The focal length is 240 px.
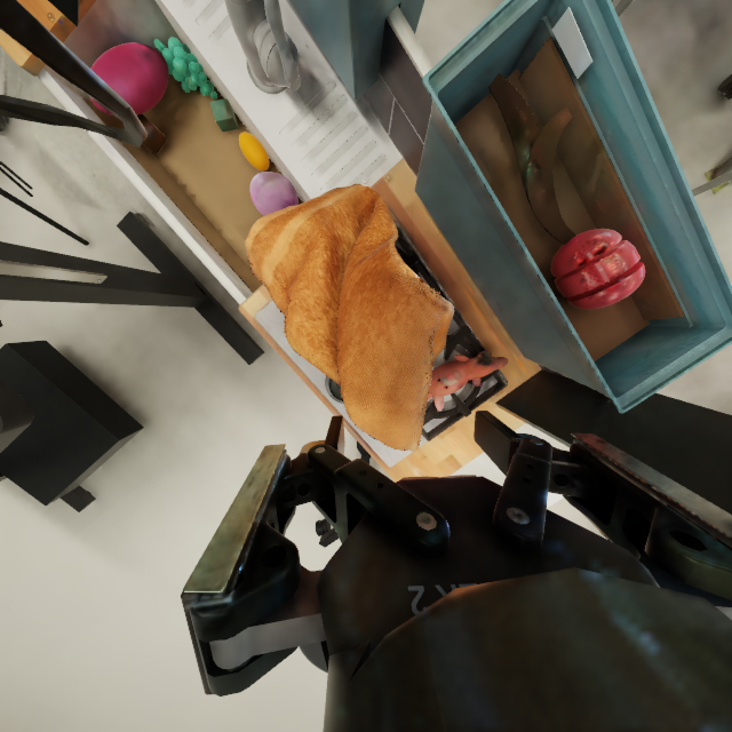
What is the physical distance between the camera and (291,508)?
10.4 cm

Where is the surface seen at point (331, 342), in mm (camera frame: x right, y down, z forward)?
(-29, -20, 198)

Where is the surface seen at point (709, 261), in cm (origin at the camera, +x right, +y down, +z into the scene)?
(23.2, -7.1, 16.0)

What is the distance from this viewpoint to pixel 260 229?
0.195m

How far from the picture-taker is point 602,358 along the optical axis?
0.218 m

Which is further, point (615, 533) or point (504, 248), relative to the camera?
point (504, 248)

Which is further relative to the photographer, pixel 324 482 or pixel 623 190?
pixel 623 190

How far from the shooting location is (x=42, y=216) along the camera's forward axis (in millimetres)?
717

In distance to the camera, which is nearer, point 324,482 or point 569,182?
point 324,482

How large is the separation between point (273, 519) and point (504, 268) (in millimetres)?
230

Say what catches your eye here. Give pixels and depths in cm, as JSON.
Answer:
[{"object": "green block", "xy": [229, 120], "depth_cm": 33.6}, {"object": "red toy", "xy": [587, 260], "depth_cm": 16.2}, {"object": "faucet", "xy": [259, 26], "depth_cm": 21.2}, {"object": "orange towel", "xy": [353, 317], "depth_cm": 17.2}]

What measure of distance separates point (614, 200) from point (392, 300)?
184 millimetres

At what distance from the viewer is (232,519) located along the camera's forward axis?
2.68 inches

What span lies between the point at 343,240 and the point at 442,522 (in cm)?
20.7

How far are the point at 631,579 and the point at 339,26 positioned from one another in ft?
1.103

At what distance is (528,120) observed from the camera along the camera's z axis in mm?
154

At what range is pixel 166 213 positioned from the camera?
303 millimetres

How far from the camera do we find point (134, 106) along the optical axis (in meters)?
0.297
